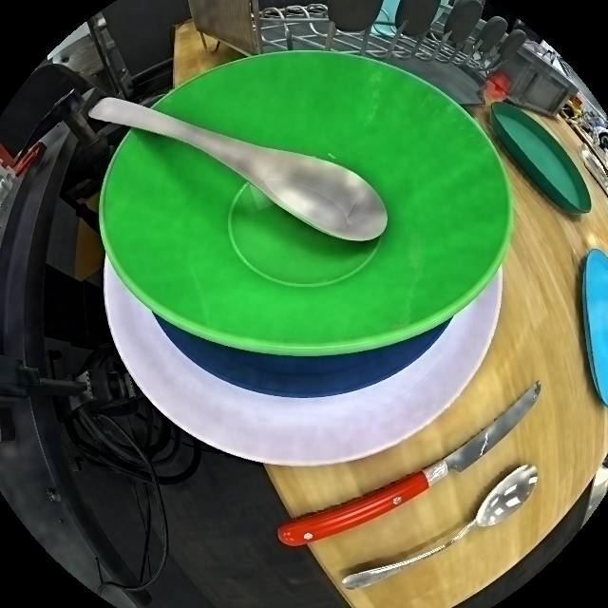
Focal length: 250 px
Given 210 millimeters, is the butter knife seen at <330, 524> nearer the camera than that? yep
Which is farther away in this picture, the dark green plate seen at <508, 123> or the spot at pixel <307, 535>? Answer in a sentence. Of the dark green plate seen at <508, 123> and the spot at pixel <307, 535>, the one sitting further away is the dark green plate seen at <508, 123>.
Please tell me the depth of the spot at pixel <225, 282> as seen from the camera. Answer in a sentence. From the viewpoint of this photo, the spot at pixel <225, 282> is 95 millimeters away.
How far does the camera sit from the spot at pixel <325, 428>? Answer in a sentence. In this image, the depth of the spot at pixel <325, 428> is roughly 107 millimeters.
Camera distance of the spot at pixel <218, 126>? Answer in a sentence. From the lens, the spot at pixel <218, 126> is about 107 millimeters away.
How far is the spot at pixel <391, 127> from me, looking through this camera? Answer in a sentence. The camera's distance to the spot at pixel <391, 127> comes out to 107 millimeters.
